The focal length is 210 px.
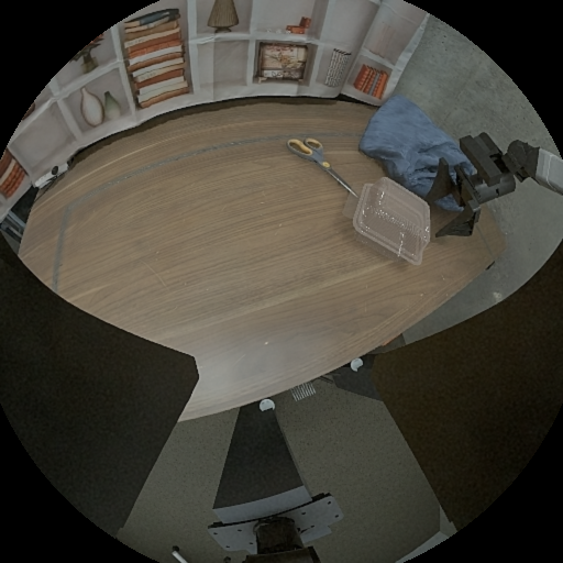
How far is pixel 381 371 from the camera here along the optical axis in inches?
2.77

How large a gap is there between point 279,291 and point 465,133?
932 mm

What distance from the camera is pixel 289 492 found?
0.617ft

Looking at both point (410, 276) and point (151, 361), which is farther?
point (410, 276)

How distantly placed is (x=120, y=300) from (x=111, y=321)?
0.04 metres

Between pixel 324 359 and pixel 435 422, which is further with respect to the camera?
pixel 324 359

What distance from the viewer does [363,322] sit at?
0.932ft

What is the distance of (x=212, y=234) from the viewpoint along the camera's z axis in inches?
11.89

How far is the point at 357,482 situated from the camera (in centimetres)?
82.9

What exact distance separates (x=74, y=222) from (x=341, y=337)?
554 mm

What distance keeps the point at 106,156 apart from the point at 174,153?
0.23m

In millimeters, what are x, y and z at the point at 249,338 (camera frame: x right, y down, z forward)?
(-41, 72, 259)

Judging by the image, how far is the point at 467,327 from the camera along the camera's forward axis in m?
0.03

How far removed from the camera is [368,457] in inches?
35.33

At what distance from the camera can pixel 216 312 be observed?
264 millimetres

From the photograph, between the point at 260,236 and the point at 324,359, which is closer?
the point at 324,359

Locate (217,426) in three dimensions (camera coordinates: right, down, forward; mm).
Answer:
(-340, 764, 899)
